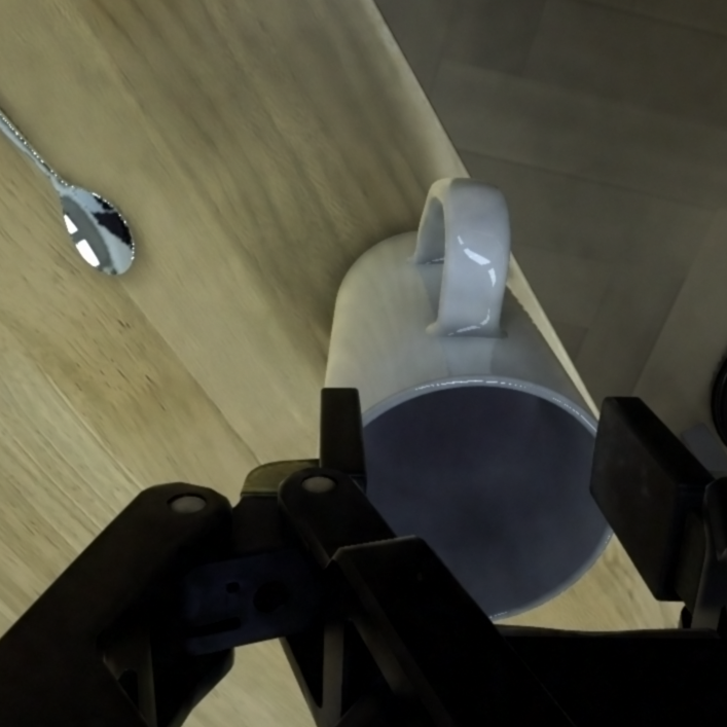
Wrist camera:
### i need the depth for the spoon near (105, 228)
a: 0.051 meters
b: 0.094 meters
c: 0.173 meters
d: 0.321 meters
d

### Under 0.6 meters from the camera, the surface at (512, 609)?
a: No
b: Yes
b

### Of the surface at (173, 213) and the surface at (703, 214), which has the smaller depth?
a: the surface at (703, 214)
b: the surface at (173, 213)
b

